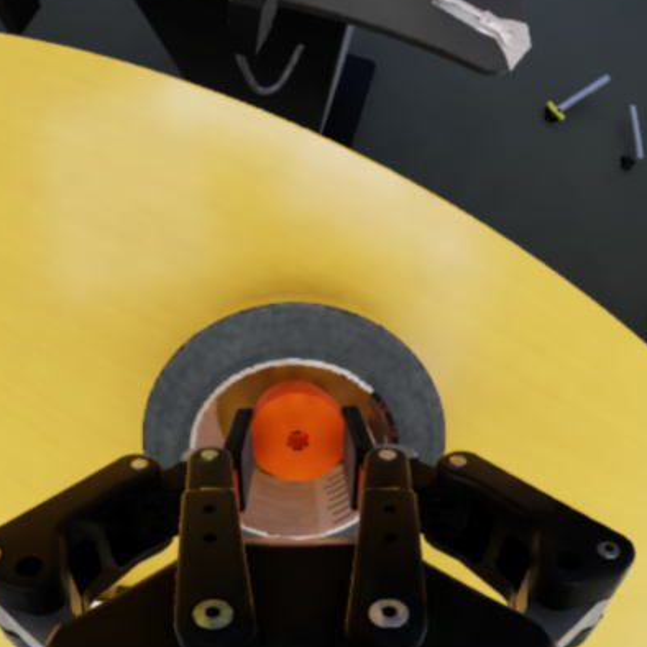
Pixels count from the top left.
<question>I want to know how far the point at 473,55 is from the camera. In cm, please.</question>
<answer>24.0 cm</answer>
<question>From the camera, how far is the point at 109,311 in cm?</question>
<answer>17.7 cm</answer>
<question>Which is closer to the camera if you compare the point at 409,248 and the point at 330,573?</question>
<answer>the point at 330,573</answer>
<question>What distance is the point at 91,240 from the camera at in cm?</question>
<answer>17.0 cm</answer>
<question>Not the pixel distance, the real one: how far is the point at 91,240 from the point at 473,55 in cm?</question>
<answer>28.5 cm</answer>
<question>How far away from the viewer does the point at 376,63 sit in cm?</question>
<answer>112.5 cm</answer>
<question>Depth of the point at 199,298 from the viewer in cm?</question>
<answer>18.0 cm</answer>
